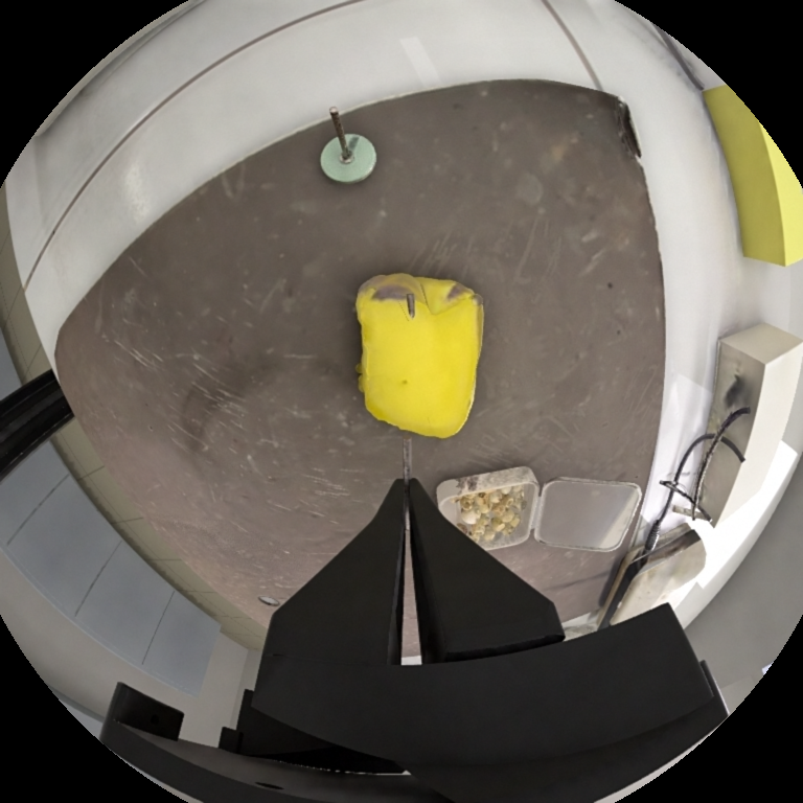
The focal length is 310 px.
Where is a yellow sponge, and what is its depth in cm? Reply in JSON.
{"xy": [443, 359], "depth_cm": 11.8}
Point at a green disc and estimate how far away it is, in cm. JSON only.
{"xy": [344, 154], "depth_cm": 9.4}
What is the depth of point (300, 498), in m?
0.185
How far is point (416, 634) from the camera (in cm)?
28.7
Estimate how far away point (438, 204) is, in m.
0.112
